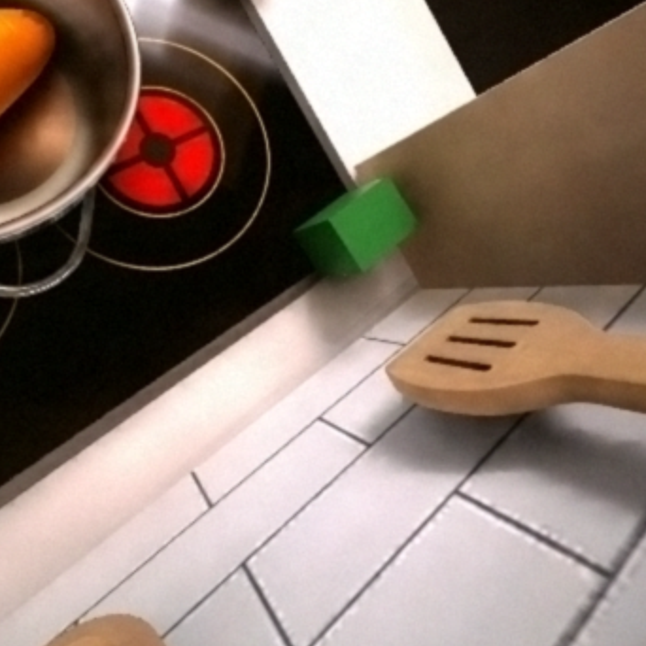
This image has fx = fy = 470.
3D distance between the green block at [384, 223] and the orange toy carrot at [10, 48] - 0.158 m.
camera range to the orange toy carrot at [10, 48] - 0.136 m.
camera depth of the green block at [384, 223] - 0.201 m.
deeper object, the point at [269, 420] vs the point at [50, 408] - The point at [269, 420].
